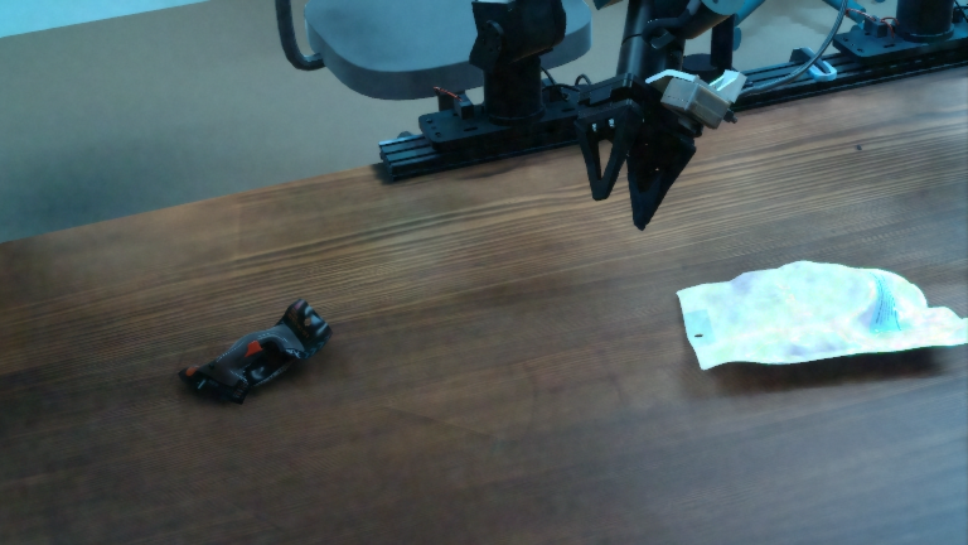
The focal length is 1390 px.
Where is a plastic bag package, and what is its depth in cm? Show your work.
Pixel: (816, 312)
Opposite edges: (684, 324), (924, 297)
Apparent span = √((924 − 684)² + (324 − 297)²) = 242 px
Actual span ≈ 21.0 cm
Distance from the camera = focal length × actual span ÷ apparent span = 1390 × 21.0 ÷ 242 = 120.6 cm
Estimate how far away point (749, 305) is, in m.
1.20
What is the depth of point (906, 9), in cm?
157.4
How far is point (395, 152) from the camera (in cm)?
148.1
